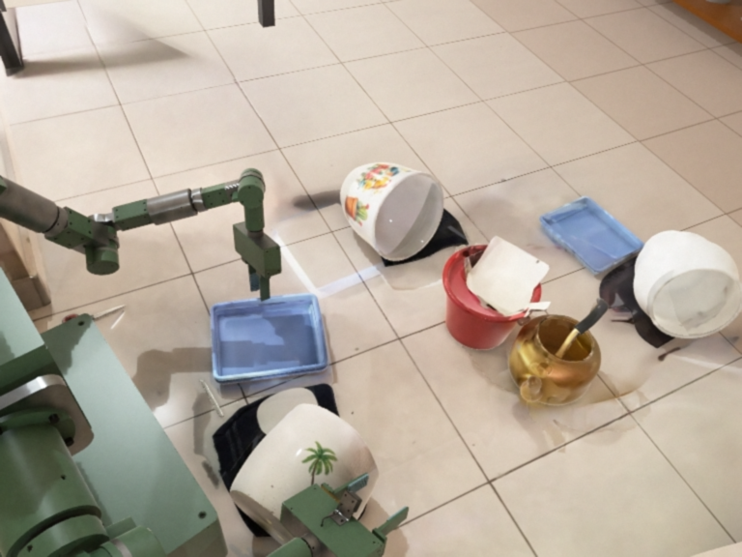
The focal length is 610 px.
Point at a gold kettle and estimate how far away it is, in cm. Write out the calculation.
Location: (552, 360)
Endpoints: (548, 404), (560, 315)
Size in the image = sqrt((560 - 548)**2 + (404 - 315)**2) = 90 px
Actual size ~ 20.8 cm
Distance = focal length * actual size / size in the image = 610 * 20.8 / 90 = 141.0 cm
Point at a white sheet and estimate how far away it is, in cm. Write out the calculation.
Location: (498, 282)
Endpoints: (479, 261), (532, 294)
Size in the image = sqrt((532 - 479)**2 + (294 - 261)**2) = 62 px
Actual size ~ 15.1 cm
Distance = focal length * actual size / size in the image = 610 * 15.1 / 62 = 148.6 cm
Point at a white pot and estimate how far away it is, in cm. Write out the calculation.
Location: (394, 219)
Endpoints: (356, 168), (430, 238)
Size in the image = sqrt((430 - 356)**2 + (238 - 168)**2) = 102 px
Actual size ~ 28.2 cm
Distance = focal length * actual size / size in the image = 610 * 28.2 / 102 = 168.6 cm
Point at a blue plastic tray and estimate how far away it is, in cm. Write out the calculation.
Location: (590, 241)
Endpoints: (561, 206), (621, 261)
Size in the image = sqrt((621 - 561)**2 + (261 - 206)**2) = 81 px
Actual size ~ 25.0 cm
Distance = focal length * actual size / size in the image = 610 * 25.0 / 81 = 188.3 cm
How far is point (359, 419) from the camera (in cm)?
137.9
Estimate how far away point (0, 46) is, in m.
2.077
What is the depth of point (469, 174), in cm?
197.7
